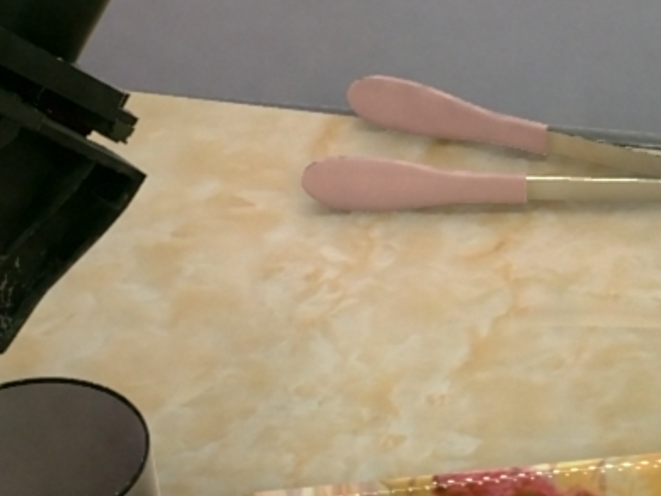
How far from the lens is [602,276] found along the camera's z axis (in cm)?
129.0

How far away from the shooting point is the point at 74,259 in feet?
3.516

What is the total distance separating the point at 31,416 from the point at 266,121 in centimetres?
31.0

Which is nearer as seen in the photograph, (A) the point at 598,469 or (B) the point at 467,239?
(A) the point at 598,469

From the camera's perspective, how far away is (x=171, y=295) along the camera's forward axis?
131.4 cm

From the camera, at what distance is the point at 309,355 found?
1269 millimetres

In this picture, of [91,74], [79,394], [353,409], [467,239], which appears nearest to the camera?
[91,74]

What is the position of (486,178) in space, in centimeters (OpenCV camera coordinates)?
(6.6, -3.0, 132.7)

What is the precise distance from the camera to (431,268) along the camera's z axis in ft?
4.293

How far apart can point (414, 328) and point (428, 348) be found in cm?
1.6

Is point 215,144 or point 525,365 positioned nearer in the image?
point 525,365

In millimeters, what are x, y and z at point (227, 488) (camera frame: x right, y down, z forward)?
(-40, 92, 1206)

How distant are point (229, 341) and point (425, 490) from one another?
0.481ft

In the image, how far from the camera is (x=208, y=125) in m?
1.419

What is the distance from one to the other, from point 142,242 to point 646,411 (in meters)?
0.252

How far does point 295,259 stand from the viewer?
1.325m

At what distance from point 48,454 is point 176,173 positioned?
0.266 meters

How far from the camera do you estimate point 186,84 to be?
153.6cm

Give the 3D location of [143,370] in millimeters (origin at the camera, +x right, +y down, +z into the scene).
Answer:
(-76, 50, 1274)

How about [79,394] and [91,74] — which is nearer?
[91,74]

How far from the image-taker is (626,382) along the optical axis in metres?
1.231

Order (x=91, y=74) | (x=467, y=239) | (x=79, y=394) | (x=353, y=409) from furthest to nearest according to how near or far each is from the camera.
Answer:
(x=467, y=239)
(x=353, y=409)
(x=79, y=394)
(x=91, y=74)

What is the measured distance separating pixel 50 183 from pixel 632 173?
14.42 inches
